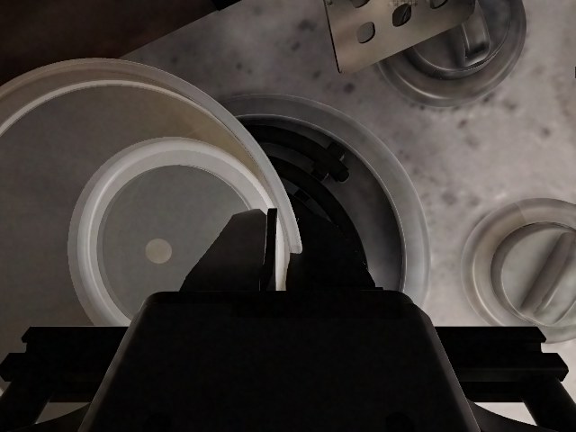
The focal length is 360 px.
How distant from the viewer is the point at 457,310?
14.3 centimetres

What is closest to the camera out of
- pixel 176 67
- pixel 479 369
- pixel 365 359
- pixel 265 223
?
pixel 365 359

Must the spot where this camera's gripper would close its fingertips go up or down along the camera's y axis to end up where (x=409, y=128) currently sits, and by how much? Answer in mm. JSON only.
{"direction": "up", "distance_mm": 41}

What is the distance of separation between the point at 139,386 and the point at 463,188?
142 mm

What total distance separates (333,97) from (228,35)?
0.053 m

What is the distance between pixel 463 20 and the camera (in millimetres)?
81

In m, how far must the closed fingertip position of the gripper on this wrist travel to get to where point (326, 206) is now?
0.031

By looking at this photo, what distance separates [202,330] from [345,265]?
0.051 m

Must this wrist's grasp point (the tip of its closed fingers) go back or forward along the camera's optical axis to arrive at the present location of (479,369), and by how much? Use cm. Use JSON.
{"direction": "back", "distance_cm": 4.3}

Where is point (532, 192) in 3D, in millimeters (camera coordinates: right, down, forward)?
(93, -9, 138)

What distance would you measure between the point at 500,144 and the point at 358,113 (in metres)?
0.055

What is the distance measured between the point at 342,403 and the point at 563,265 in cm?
12.7

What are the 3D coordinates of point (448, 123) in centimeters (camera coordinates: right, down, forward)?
(6.3, -3.6, 14.2)

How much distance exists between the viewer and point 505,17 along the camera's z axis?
0.417ft

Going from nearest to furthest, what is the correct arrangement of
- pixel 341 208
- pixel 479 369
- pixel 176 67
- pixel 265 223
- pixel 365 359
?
pixel 365 359 → pixel 479 369 → pixel 265 223 → pixel 341 208 → pixel 176 67

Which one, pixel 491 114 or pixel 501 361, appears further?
pixel 491 114

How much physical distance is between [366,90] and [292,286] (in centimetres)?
10.3

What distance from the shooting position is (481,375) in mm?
63

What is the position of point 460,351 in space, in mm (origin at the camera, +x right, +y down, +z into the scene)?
(33, 26, 69)

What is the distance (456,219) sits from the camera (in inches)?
5.61

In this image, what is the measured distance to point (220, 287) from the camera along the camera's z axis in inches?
2.69

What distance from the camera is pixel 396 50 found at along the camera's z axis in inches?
3.44

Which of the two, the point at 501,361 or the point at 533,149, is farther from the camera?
the point at 533,149

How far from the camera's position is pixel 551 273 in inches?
4.78

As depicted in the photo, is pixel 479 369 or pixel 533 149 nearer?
pixel 479 369

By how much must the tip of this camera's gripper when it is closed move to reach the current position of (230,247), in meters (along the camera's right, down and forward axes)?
(-0.012, 0.001, -0.025)

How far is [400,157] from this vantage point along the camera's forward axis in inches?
5.72
